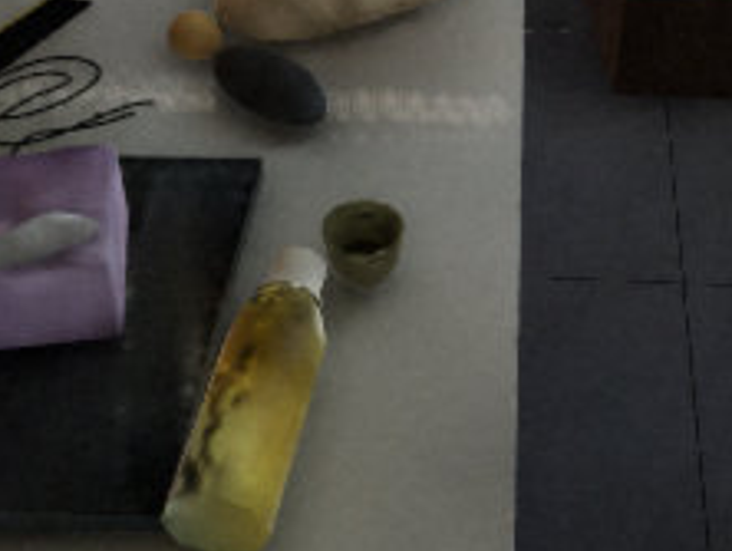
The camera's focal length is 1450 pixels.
the tea cup located at (354,242) z distance from camera - 3 ft
distance from camera to pixel (647,407) - 6 ft
pixel (588,136) depth value - 7 ft
camera depth of pixel (644,80) - 7 ft
d(pixel (588,136), pixel (390,169)) - 4 ft
dist the tea cup located at (354,242) to pixel (647,407) - 3 ft
